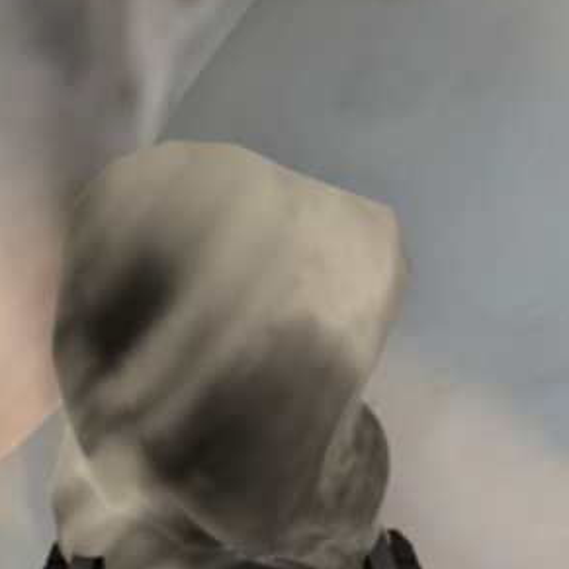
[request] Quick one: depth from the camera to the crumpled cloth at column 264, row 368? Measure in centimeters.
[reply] 8.1 cm
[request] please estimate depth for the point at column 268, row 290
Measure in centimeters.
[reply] 8.1 cm
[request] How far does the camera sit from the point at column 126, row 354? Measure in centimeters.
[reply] 7.8 cm
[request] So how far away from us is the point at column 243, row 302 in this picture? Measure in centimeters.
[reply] 7.9 cm
